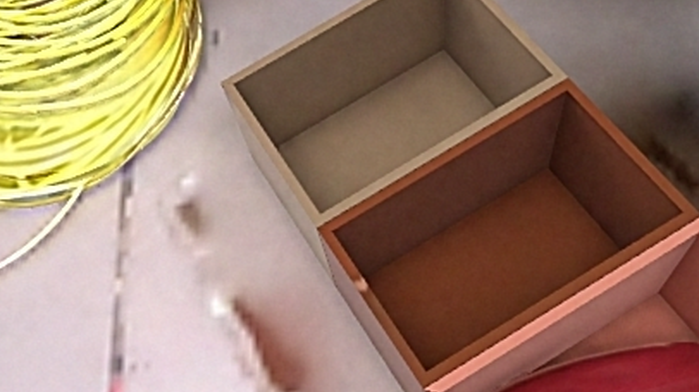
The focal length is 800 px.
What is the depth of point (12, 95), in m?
0.581
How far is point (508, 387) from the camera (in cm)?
44.9
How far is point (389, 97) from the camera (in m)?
0.582
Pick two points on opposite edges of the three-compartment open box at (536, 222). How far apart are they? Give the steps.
Actual size ~ 17.8 cm
Opposite edges: (366, 333), (642, 154)
Size in the image = sqrt((642 - 366)**2 + (333 - 154)**2) = 329 px
